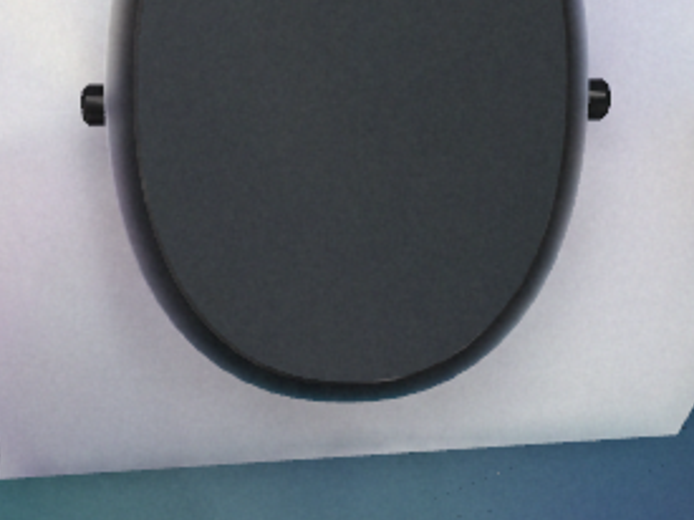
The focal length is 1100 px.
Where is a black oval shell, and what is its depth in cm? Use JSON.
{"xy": [324, 223], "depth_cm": 15.9}
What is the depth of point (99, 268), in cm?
18.5
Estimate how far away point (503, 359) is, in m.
0.19
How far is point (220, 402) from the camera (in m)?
0.19
